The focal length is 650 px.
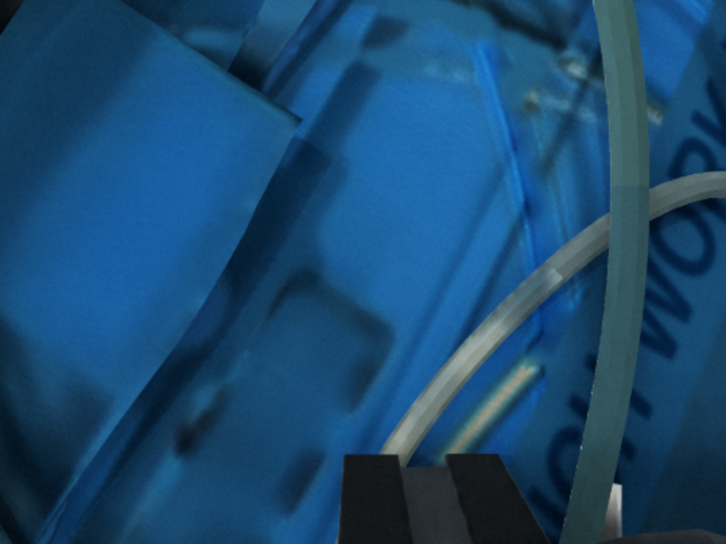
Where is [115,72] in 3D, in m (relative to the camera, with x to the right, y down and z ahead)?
(-0.036, -0.029, 0.095)

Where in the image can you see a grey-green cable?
(632, 168)

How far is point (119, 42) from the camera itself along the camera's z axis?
9.5 cm

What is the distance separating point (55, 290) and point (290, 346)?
0.113 feet

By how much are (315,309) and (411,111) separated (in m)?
0.037

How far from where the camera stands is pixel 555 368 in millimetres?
100

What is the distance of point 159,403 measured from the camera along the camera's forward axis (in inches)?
3.80

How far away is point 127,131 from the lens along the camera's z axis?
0.093 m

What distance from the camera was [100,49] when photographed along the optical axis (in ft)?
0.312

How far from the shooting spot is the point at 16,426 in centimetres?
8.8

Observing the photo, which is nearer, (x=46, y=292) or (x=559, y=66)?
(x=46, y=292)

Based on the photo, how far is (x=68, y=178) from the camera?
0.092 meters

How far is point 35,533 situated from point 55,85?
2.49 inches

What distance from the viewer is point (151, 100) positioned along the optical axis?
9.4cm

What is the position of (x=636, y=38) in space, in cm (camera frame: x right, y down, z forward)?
(3.7, -3.2, 9.0)

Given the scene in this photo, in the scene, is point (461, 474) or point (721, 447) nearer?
point (461, 474)

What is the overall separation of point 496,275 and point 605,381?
23mm
